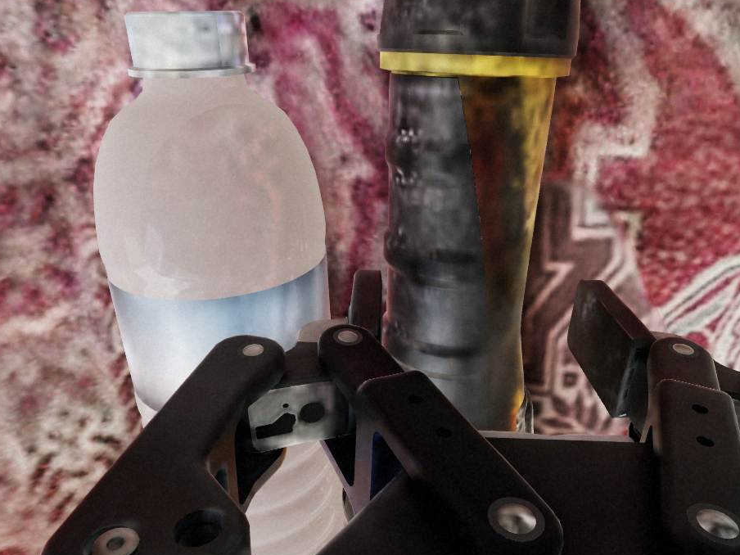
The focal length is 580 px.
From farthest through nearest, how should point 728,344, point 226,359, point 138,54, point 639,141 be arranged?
point 728,344
point 639,141
point 138,54
point 226,359

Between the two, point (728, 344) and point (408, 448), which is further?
point (728, 344)

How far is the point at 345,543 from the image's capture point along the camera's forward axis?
0.244 ft

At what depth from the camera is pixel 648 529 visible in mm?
78

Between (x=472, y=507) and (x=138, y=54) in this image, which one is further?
(x=138, y=54)

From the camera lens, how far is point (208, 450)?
3.46 inches

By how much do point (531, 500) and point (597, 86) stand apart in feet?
0.43

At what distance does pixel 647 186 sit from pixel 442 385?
8.3 centimetres

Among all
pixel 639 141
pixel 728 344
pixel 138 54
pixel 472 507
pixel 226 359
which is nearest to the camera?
pixel 472 507

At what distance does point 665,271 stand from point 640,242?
0.042 ft

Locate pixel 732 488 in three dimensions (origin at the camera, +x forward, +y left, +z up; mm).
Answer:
(77, -49, -29)

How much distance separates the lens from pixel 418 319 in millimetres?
165

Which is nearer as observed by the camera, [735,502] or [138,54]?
[735,502]

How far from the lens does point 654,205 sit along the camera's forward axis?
168 mm

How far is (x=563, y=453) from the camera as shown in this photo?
0.09 meters

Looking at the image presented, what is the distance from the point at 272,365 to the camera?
110 mm

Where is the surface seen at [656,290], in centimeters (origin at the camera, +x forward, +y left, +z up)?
(18.2, -9.1, -0.4)

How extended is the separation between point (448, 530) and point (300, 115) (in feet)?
0.42

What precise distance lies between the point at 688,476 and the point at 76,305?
0.17 m

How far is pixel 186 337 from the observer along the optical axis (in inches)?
5.83

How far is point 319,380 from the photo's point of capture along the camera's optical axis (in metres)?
0.12

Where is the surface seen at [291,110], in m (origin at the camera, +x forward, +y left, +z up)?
(0.171, 0.023, 0.048)

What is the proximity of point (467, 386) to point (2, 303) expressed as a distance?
132 millimetres
